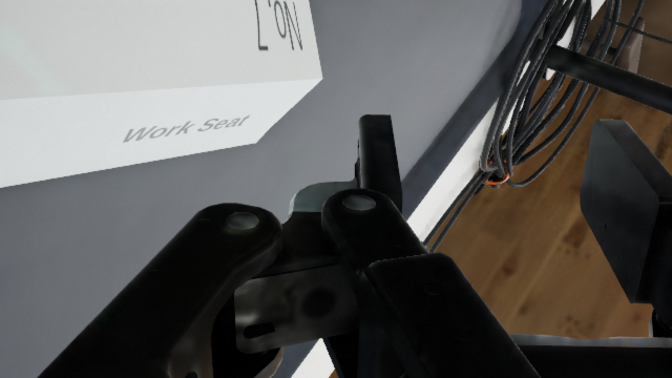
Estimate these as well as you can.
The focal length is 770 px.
<question>For the fingertips, which is closer: the surface at (310, 99) or the surface at (245, 95)?</question>
<answer>surface at (245, 95)</answer>
<question>Quick one: lateral offset from the jaws to the surface at (326, 123) (cm)? A rough figure will do.</question>
<answer>left 4</answer>
<question>What advance is still needed to bring the fingertips level with the surface at (326, 123) (cm)? A rough figure will do. Leave out the unit.</question>
<answer>29</answer>
